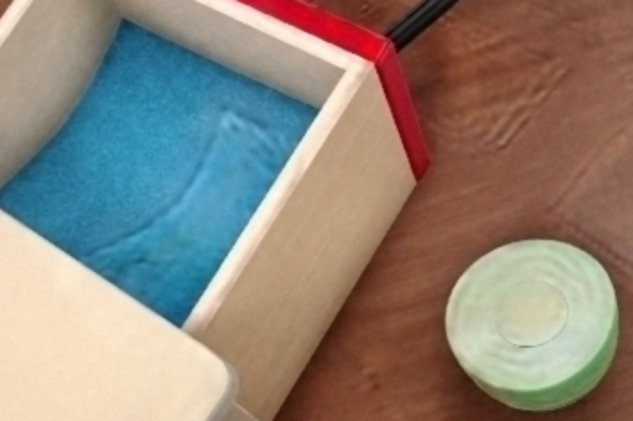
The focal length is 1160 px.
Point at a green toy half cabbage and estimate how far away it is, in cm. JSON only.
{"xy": [533, 353], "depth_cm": 33.5}
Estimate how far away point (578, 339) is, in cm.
33.3
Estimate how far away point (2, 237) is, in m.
0.305
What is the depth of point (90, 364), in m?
0.288
